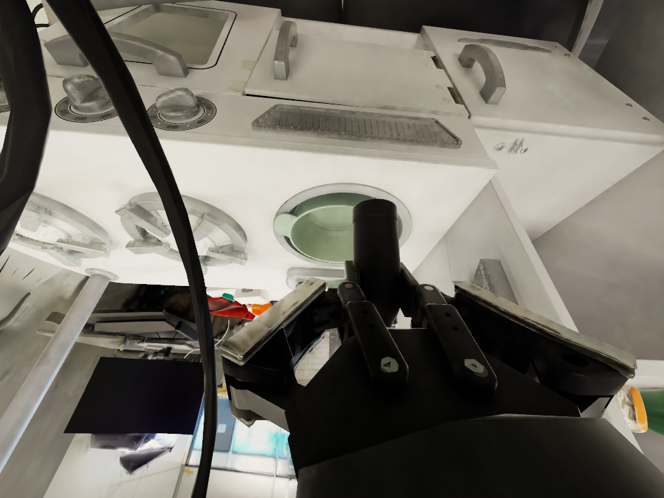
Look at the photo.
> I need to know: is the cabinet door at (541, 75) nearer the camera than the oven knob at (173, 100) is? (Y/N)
N
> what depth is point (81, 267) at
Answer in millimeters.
375 millimeters
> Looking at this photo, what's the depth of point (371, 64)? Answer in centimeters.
30.5 centimeters
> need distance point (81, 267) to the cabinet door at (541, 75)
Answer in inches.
29.7 inches
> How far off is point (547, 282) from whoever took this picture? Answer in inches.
6.3 inches
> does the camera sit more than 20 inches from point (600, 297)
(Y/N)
N
